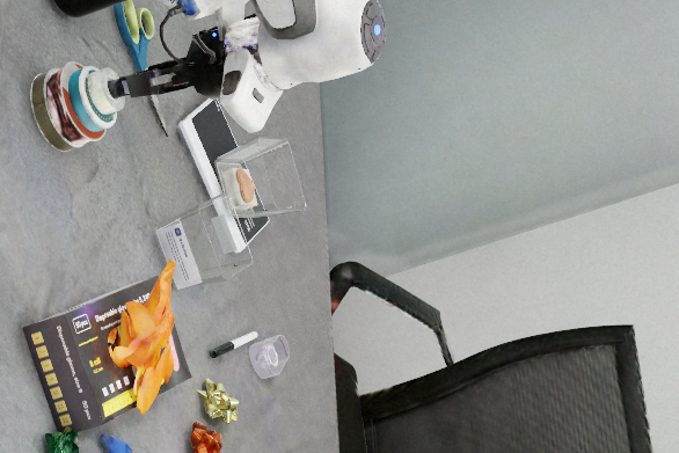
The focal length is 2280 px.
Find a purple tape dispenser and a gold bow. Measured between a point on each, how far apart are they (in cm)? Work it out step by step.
Purple tape dispenser: pixel (275, 360), depth ≈ 303.5 cm
Gold bow: pixel (220, 401), depth ≈ 285.5 cm
Offset in the image plane ≈ 8.0 cm
Depth offset = 303.5 - 285.5 = 18.0 cm
Distance = √(offset in the image plane² + depth offset²) = √(8.0² + 18.0²) = 19.7 cm
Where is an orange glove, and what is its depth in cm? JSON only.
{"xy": [152, 329], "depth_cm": 258.6}
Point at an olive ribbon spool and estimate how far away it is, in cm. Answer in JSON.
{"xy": [41, 121], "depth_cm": 269.9}
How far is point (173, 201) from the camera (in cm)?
295.5
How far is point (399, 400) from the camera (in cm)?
392.0
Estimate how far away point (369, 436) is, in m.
3.945
